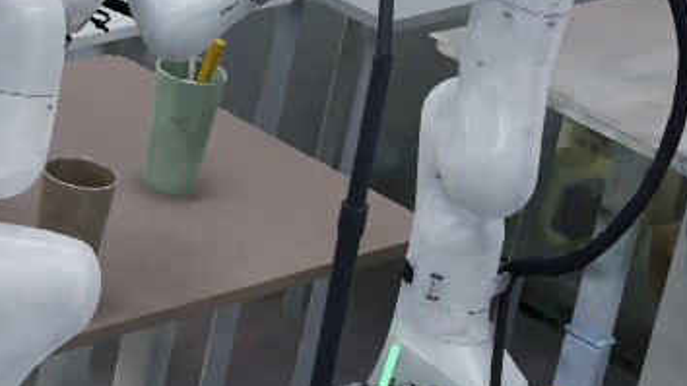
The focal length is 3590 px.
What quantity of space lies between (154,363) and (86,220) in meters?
0.66

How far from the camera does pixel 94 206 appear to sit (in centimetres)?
409.7

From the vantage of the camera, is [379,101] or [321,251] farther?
[321,251]

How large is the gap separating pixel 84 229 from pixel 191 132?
41.0 centimetres

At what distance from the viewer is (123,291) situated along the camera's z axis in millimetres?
4233

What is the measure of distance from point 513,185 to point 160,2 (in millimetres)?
460

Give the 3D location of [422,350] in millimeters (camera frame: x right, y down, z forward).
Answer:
(94, 188, 4295)

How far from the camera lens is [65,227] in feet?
13.46

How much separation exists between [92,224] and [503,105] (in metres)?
0.49

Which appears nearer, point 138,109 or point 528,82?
point 528,82

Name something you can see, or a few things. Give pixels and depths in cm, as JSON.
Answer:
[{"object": "light green cup", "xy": [171, 150], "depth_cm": 449.4}]

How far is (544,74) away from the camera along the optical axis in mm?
4187

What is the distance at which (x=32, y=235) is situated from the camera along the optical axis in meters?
3.63

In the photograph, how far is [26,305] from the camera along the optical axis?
3.61 metres

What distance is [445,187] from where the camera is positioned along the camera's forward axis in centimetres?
429.2

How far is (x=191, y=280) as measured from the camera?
4.30 m

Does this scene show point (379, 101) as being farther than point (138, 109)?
No

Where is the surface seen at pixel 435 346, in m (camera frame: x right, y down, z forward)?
(0.110, 0.183, 4.289)
